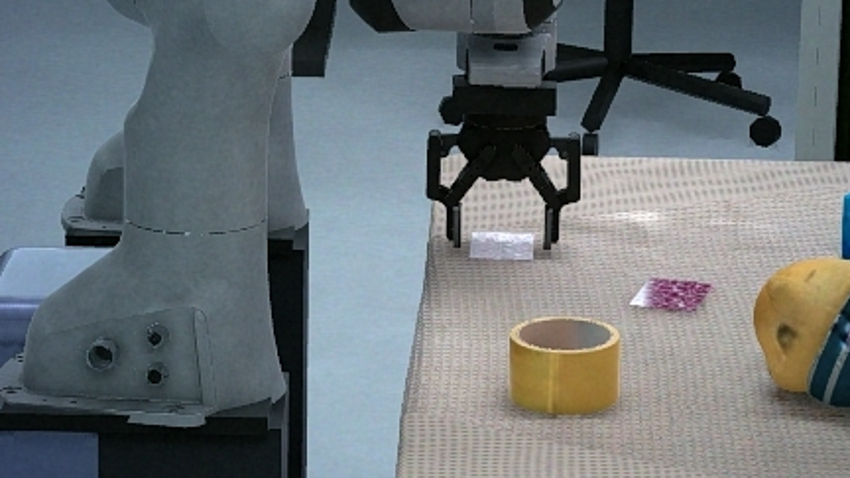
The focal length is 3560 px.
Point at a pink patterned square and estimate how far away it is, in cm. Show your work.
Pixel: (695, 294)
Edges: (639, 291), (704, 297)
Size in the image = sqrt((704 - 639)^2 + (297 - 291)^2) = 65 px
Real size ≈ 5.7 cm
Depth = focal length * real size / size in the image = 3560 * 5.7 / 65 = 312.2 cm
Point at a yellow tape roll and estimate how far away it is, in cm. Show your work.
Pixel: (569, 353)
Edges: (510, 365), (619, 365)
Size in the image = 619 - 510 = 109 px
Real size ≈ 8.5 cm
Depth = focal length * real size / size in the image = 3560 * 8.5 / 109 = 277.6 cm
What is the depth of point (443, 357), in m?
2.892
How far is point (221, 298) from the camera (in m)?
2.702
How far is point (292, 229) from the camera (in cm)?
320.9
